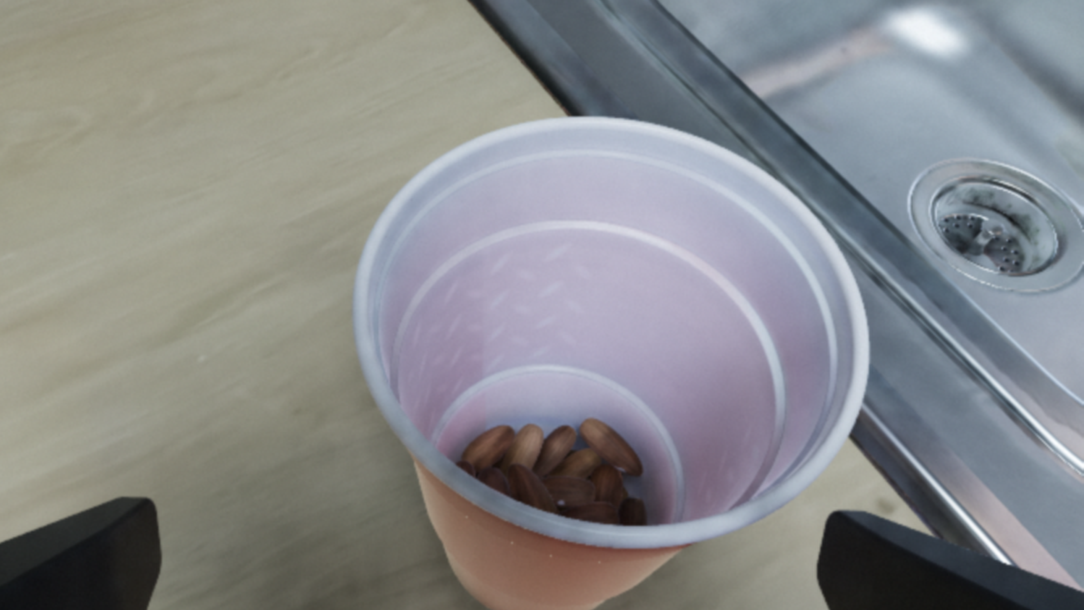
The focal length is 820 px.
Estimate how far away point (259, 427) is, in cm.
27.6
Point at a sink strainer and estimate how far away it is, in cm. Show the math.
Pixel: (1000, 241)
Endpoints: (975, 265), (1013, 190)
Apparent span = √((1013 - 975)² + (265 - 190)²) = 84 px
Actual span ≈ 5.8 cm
Depth = focal length · actual span / apparent span = 820 · 5.8 / 84 = 56.6 cm
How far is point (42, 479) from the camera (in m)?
0.264
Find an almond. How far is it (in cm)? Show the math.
Pixel: (626, 461)
Endpoints: (585, 420), (639, 475)
Apparent span = √((639 - 585)² + (475 - 420)²) = 77 px
Actual span ≈ 2.3 cm
Depth = focal length · actual span / apparent span = 820 · 2.3 / 77 = 24.5 cm
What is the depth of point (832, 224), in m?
0.335
